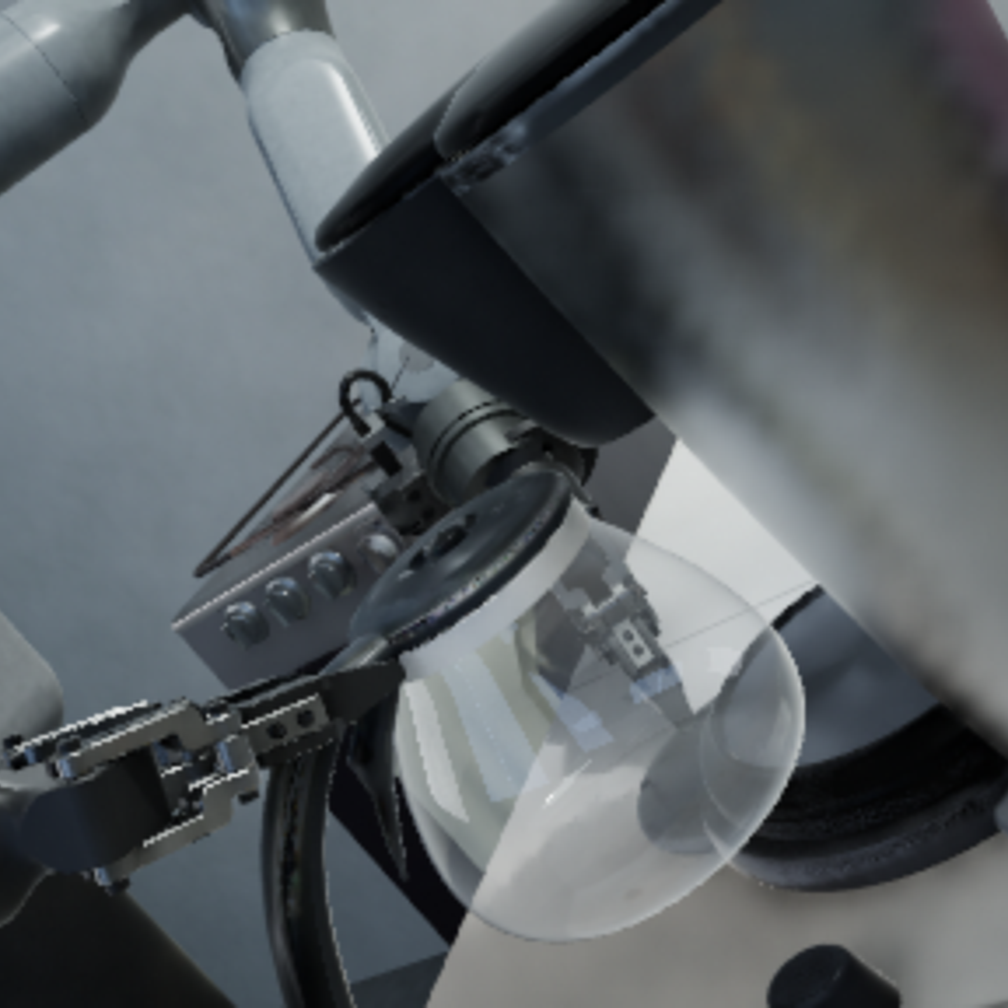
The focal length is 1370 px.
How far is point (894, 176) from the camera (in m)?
0.37
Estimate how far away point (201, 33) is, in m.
1.73
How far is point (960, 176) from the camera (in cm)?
37.6
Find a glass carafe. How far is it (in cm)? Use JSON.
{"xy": [526, 747], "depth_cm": 44.2}
